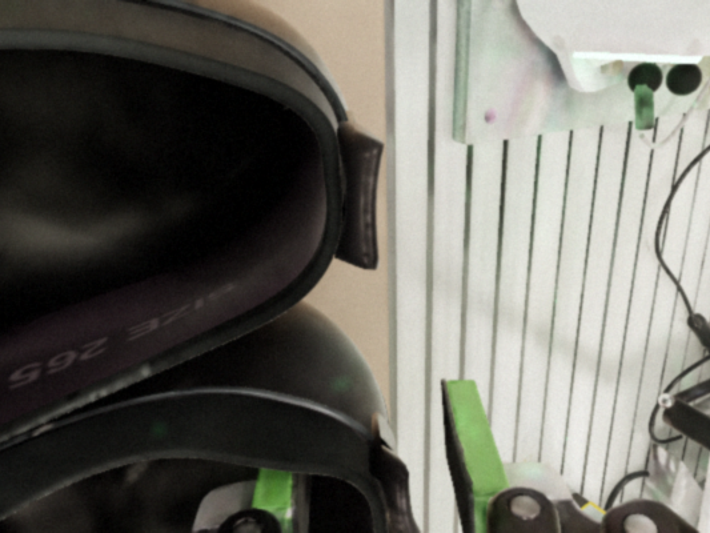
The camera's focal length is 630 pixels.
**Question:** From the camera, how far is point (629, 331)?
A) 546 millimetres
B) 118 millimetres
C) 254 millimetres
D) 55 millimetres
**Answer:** A

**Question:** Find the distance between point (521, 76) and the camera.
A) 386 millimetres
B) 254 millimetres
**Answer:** A

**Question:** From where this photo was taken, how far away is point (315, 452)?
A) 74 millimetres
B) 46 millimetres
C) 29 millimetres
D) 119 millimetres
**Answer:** D

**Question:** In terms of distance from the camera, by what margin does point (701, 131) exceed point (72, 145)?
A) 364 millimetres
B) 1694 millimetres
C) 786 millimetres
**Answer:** A

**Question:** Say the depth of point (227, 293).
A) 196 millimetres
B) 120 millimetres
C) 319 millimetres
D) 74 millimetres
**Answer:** B

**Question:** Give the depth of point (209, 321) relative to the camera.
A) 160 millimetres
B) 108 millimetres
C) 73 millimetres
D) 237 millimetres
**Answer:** B

